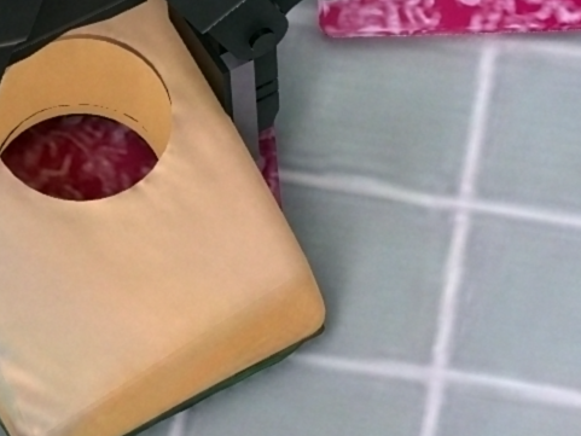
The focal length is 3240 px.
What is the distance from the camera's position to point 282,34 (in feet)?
1.964

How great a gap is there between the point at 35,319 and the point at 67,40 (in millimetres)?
58

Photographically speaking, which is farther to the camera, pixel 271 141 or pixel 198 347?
pixel 271 141

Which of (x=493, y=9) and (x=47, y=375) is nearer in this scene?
(x=47, y=375)

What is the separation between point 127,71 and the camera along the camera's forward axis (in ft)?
2.043

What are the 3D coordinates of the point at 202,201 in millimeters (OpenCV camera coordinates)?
(-16, -3, 601)

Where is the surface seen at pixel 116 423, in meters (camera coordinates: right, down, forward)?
(-0.032, 0.038, 0.598)

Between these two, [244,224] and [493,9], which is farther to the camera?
[493,9]

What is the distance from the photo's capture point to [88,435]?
0.594 meters

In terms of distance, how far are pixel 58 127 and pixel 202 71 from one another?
0.045m

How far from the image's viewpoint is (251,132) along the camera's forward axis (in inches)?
24.45

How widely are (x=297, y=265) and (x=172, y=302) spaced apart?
2.5cm

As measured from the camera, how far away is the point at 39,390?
0.584 metres

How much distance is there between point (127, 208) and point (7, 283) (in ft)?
0.086

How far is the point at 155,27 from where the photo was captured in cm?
61.6

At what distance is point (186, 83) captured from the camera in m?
0.611

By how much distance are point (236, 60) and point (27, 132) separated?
2.41 inches

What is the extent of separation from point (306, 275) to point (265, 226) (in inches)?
0.47

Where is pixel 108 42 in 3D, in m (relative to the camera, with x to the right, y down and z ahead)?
(-0.035, -0.033, 0.615)

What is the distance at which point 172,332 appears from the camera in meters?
0.590

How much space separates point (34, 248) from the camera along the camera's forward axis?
59.7cm
